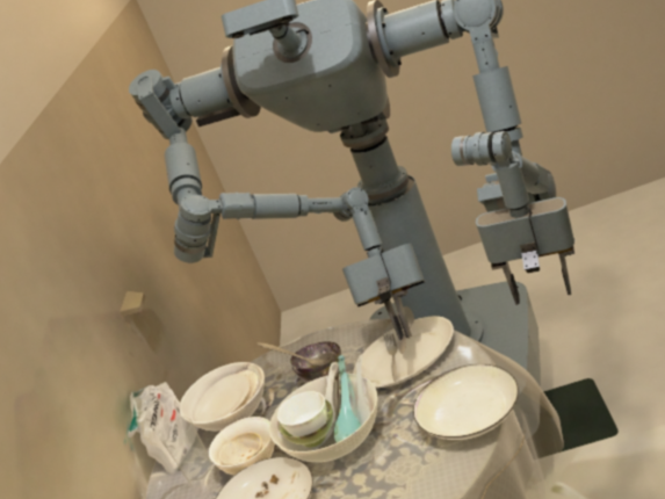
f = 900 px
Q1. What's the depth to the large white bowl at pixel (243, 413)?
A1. 6.2 feet

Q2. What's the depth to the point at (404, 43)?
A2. 6.2 feet

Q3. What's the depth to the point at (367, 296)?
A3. 6.3 feet

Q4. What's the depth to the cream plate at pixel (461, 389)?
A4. 5.8 feet

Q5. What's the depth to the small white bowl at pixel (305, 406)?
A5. 6.0 feet

